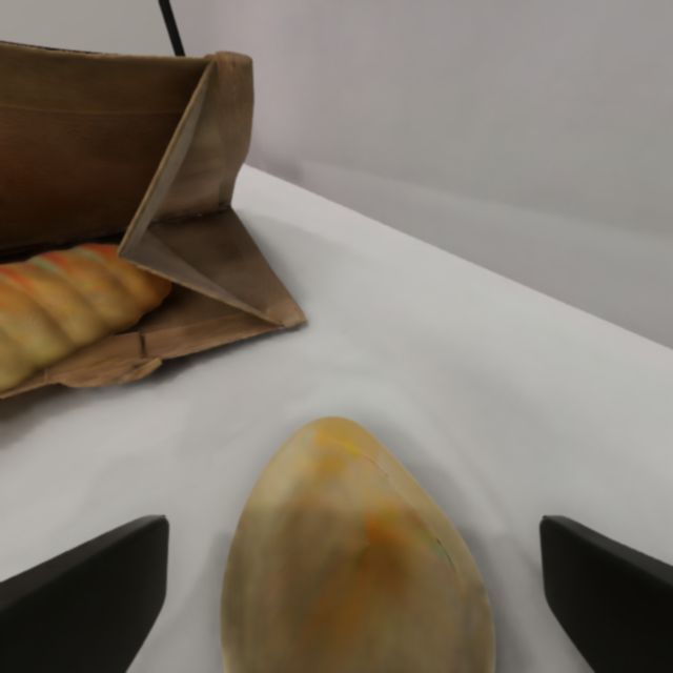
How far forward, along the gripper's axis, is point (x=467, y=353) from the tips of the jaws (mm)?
About 83 mm
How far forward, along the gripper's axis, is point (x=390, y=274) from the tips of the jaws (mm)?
About 139 mm
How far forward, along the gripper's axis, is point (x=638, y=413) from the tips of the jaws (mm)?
About 57 mm
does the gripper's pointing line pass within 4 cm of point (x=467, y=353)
No
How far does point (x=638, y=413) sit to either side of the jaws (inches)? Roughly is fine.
5 in right
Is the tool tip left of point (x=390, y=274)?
Yes
